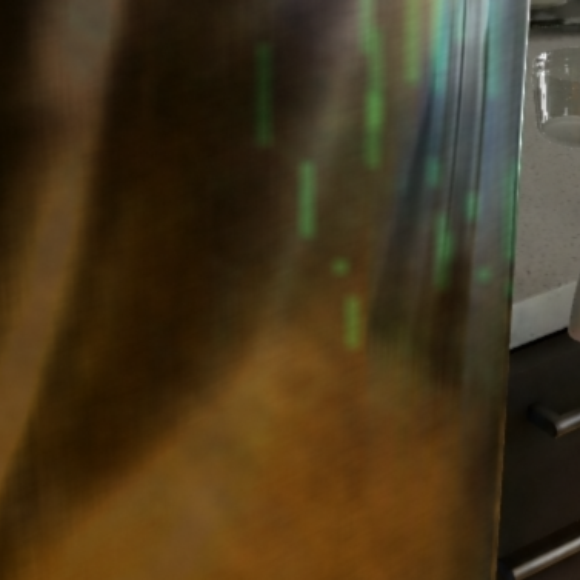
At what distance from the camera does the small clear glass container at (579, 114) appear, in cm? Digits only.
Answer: 144.6
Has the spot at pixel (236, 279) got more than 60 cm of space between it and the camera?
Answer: Yes.
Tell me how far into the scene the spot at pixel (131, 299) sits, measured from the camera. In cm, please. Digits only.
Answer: 73.5
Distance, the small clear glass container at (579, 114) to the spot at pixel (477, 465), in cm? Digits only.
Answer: 56.8
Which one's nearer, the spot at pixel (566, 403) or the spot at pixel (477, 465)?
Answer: spot at pixel (477, 465)
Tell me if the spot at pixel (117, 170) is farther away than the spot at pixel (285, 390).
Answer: No.
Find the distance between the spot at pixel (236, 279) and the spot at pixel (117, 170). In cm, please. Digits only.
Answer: 9.0
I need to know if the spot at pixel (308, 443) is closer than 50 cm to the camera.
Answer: No.
